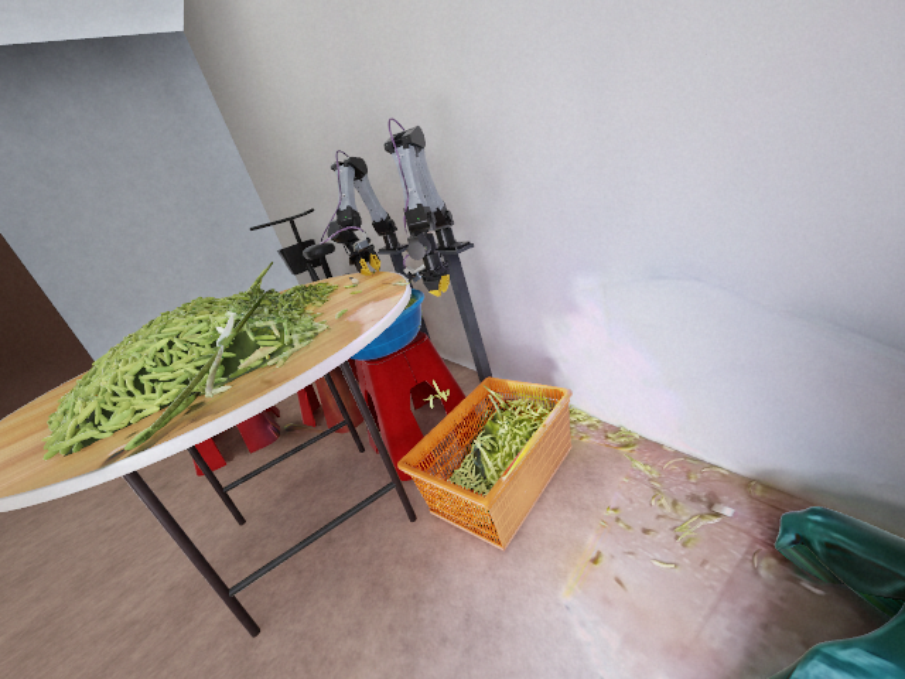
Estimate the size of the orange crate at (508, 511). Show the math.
Real size ≈ 56.0 cm
Opposite edges: (442, 520), (531, 383)
Size in the image = sqrt((531 - 442)^2 + (520 - 383)^2) = 163 px
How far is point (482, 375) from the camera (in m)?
1.641
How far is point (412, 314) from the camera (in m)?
1.406
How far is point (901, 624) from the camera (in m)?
0.644
